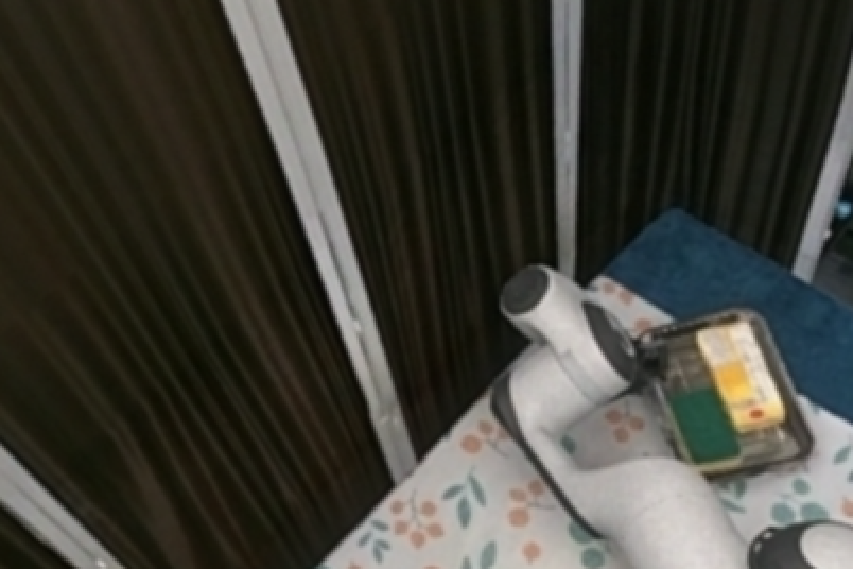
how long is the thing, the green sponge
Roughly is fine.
0.1 m
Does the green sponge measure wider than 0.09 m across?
No
